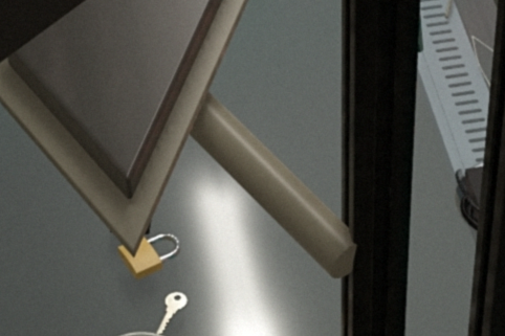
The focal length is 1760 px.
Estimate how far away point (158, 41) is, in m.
0.92
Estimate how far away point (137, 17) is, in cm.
93.2
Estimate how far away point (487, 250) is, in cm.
74.2
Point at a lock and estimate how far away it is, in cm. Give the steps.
Location: (145, 258)
Edge pixels: (125, 264), (178, 240)
Size in pixels = √((178 − 125)² + (264 − 240)²) = 58 px
Real size ≈ 4.4 cm
Depth = focal length × real size ÷ size in pixels = 1760 × 4.4 ÷ 58 = 133.5 cm
